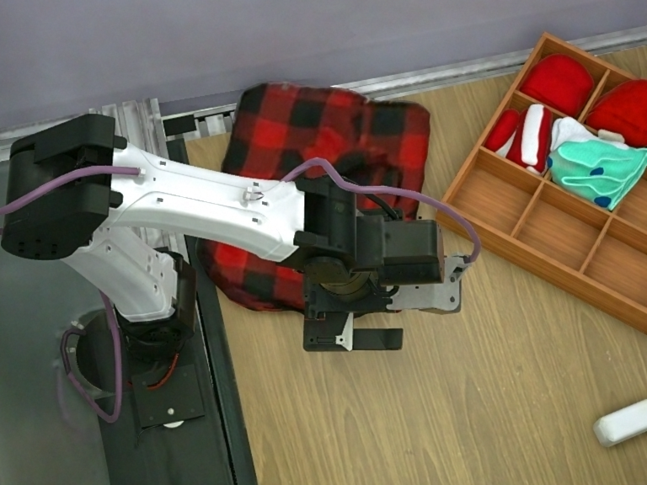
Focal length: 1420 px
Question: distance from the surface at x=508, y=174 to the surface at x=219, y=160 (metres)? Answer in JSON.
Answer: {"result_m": 0.33}

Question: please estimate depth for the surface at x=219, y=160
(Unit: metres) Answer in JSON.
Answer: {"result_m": 1.66}

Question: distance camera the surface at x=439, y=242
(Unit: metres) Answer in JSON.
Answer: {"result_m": 1.32}

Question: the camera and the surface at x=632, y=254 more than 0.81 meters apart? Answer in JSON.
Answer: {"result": true}

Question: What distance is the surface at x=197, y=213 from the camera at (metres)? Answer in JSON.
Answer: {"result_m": 1.20}

